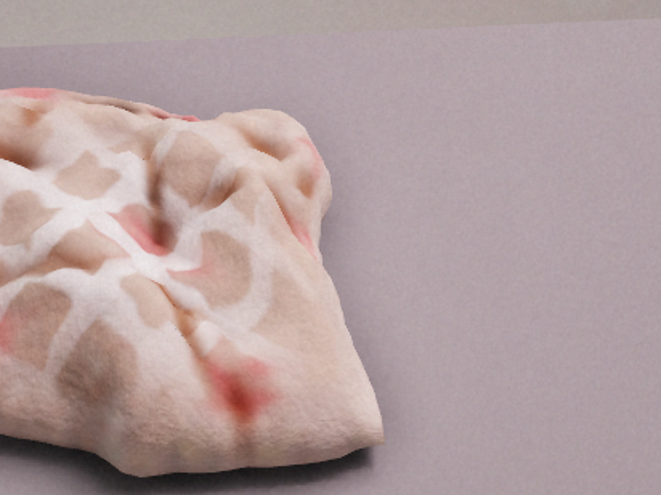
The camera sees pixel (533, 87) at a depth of 37 centimeters.
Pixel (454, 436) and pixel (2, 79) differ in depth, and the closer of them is pixel (454, 436).
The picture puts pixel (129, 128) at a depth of 32 centimeters.
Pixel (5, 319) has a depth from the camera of 28 centimeters.
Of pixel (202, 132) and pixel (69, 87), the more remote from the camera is pixel (69, 87).
